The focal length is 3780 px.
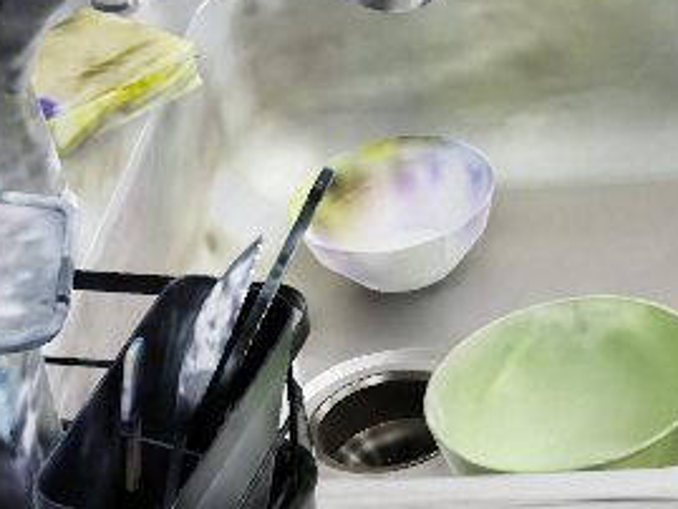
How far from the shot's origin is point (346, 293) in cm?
208.6

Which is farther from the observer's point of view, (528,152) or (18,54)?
(528,152)

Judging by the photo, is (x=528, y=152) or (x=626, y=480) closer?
(x=626, y=480)

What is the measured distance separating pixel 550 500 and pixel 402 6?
240 mm

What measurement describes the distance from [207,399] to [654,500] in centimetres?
20.3

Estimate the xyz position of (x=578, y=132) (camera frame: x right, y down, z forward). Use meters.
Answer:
(0.136, -0.069, 2.142)

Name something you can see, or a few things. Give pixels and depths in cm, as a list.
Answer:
- dark utensil (278, 273): 149.4 cm

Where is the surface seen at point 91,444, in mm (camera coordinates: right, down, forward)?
(-100, 77, 1534)

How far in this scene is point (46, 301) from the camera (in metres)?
1.635

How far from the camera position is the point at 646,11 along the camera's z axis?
6.871 ft

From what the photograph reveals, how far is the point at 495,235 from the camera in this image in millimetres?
2102

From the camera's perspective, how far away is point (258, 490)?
160.6cm

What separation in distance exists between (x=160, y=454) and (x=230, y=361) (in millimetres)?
55

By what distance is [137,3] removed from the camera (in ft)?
6.945

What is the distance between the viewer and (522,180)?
2140 millimetres

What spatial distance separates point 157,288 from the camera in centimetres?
165.3

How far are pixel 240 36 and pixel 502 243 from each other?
19.3 cm
